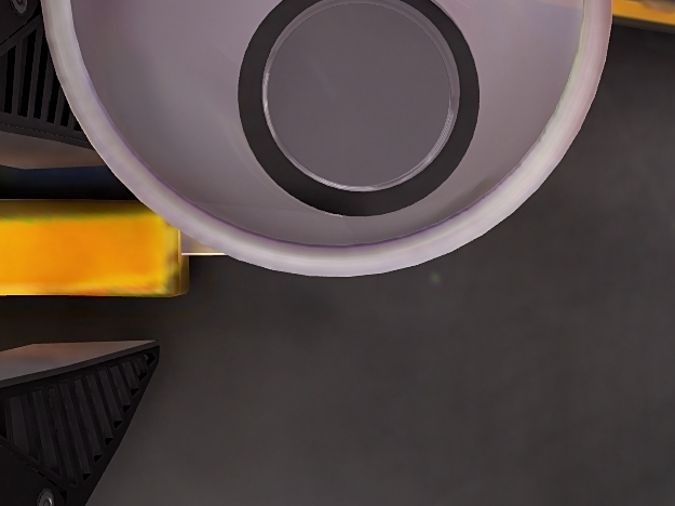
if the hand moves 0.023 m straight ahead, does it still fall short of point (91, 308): No
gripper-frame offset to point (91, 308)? Left 0.006 m, then down 0.012 m, then forward 0.011 m
